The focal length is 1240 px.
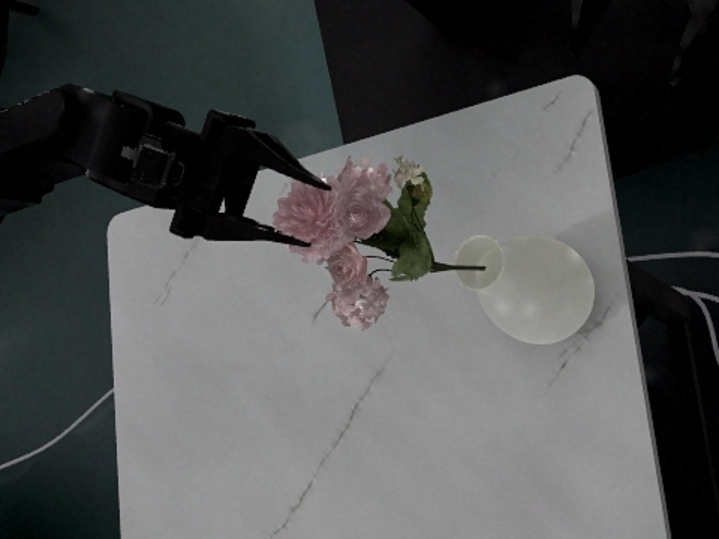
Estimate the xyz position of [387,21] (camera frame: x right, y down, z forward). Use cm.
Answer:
(4.7, -42.2, 210.8)

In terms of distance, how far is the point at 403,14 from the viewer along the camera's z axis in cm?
209.4

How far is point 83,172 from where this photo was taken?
3.584 feet

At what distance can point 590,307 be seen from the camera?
1.292m

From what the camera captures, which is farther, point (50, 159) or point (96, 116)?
point (50, 159)

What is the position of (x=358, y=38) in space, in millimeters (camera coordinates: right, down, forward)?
(-1, -398, 2131)

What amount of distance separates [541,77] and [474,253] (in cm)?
80.7

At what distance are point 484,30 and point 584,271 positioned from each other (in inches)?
32.72

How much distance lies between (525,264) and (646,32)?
0.799 metres

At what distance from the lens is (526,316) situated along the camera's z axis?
4.048 feet

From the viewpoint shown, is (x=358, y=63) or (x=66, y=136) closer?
(x=66, y=136)

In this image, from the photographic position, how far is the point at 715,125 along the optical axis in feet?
6.493

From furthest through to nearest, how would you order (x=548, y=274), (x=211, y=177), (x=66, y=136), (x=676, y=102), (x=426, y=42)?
(x=426, y=42), (x=676, y=102), (x=548, y=274), (x=66, y=136), (x=211, y=177)

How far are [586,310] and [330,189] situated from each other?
427mm

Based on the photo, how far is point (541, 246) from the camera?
1244mm

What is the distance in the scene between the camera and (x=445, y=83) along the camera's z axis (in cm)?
202.8

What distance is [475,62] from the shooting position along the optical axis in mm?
2007
